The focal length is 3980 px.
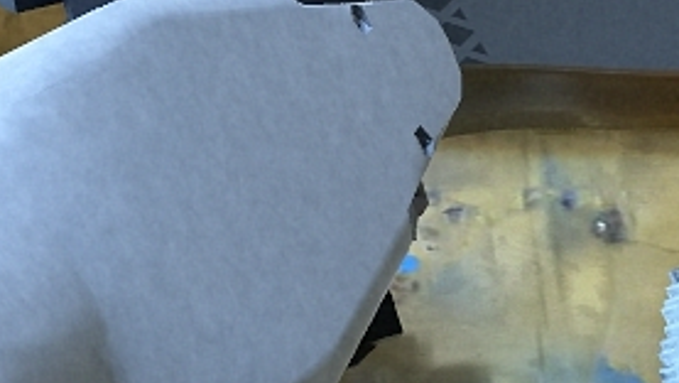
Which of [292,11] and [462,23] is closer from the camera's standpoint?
[292,11]

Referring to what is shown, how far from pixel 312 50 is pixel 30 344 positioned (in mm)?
149

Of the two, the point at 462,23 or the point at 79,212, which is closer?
the point at 79,212

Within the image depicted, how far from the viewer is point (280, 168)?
0.811m

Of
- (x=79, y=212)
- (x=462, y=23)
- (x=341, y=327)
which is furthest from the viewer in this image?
(x=462, y=23)

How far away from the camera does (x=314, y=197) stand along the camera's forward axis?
2.683ft

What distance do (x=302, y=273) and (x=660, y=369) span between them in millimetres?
300

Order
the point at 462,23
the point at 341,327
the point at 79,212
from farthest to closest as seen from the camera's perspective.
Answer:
the point at 462,23 → the point at 341,327 → the point at 79,212

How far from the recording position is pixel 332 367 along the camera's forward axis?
799 mm

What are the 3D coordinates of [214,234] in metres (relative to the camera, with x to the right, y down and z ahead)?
(-0.024, 0.008, 0.781)

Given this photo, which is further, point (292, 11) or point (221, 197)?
point (292, 11)

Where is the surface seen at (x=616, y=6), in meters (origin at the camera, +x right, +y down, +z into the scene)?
(0.087, -0.058, 1.244)

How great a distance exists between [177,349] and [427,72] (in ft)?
0.464

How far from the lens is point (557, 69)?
1.205m

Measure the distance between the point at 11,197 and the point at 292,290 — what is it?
0.079 meters

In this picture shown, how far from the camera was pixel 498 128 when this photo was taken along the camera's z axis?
1.218 m

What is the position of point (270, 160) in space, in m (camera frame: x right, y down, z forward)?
(-0.014, -0.006, 0.809)

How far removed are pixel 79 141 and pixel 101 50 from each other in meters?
0.024

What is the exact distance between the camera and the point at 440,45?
88.8 centimetres

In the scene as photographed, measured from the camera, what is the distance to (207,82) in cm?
79.9

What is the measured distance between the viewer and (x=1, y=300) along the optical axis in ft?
2.335

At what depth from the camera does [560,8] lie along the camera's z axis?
4.077 feet
